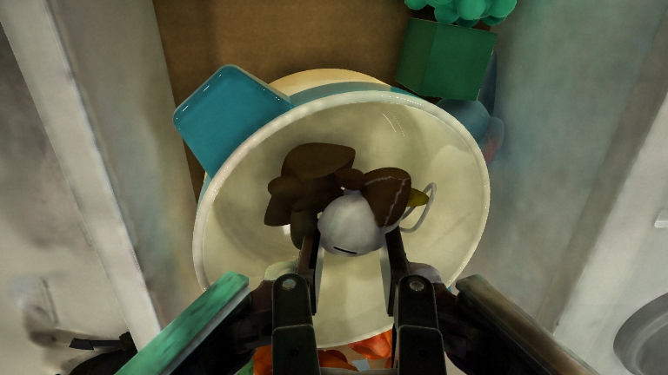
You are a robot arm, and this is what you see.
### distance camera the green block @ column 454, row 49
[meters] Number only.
0.156

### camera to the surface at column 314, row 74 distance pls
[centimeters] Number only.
15.5

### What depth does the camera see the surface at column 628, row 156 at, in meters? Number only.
0.106

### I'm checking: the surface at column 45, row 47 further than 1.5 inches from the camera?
yes

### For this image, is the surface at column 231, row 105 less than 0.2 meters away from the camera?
yes

